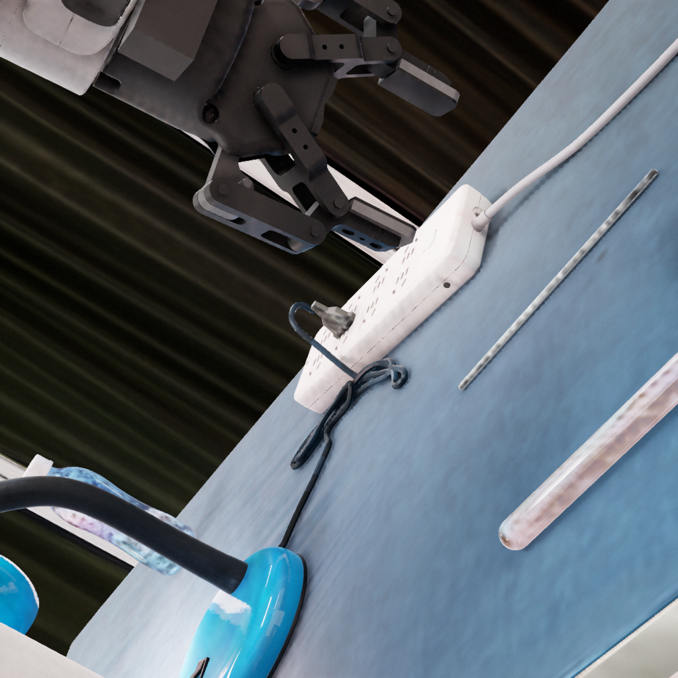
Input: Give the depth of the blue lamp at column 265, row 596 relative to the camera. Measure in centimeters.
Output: 70 centimetres
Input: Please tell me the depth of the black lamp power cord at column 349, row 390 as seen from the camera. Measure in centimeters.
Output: 85 centimetres
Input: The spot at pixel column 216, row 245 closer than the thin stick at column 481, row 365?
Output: no
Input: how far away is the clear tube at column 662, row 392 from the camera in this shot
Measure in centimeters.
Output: 45 centimetres
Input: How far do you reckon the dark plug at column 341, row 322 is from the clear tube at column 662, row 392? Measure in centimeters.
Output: 45 centimetres
